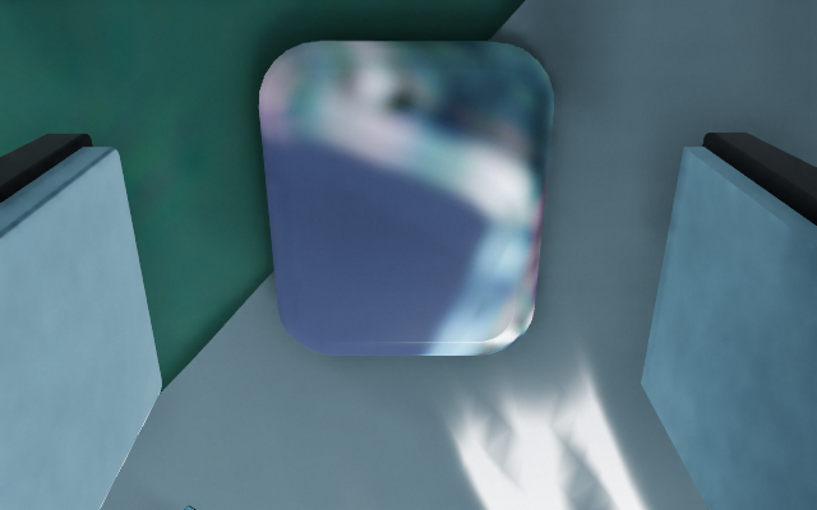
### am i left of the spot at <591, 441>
Yes

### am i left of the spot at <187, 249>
No

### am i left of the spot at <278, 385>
No

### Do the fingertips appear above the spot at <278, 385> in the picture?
Yes

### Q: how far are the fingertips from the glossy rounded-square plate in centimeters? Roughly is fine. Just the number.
2

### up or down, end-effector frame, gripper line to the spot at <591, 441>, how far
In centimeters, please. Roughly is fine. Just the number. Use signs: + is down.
4

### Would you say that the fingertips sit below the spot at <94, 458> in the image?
No

